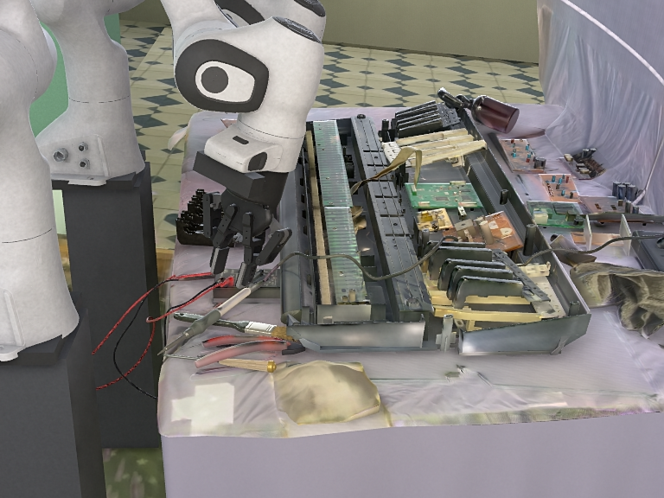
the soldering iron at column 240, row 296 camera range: 1.38 m
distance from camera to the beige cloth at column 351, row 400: 1.17 m
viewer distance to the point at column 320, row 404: 1.17 m
